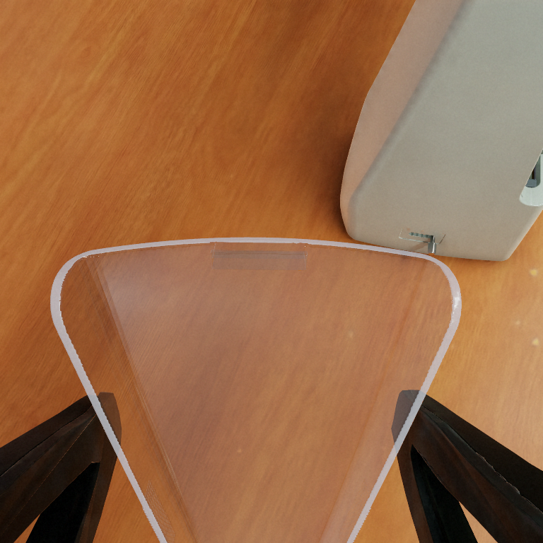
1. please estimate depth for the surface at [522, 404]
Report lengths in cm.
Estimated at 21.1 centimeters.
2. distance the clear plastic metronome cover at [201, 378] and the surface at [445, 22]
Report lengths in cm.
That's roughly 13.4 centimeters.
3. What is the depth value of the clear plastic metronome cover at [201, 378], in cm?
About 9.4 centimeters from the camera.
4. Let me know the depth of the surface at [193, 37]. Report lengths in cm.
Roughly 33.1 centimeters from the viewpoint.
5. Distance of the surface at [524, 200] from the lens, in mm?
Depth: 178 millimeters.
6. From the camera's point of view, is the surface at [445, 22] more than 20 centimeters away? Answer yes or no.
No.
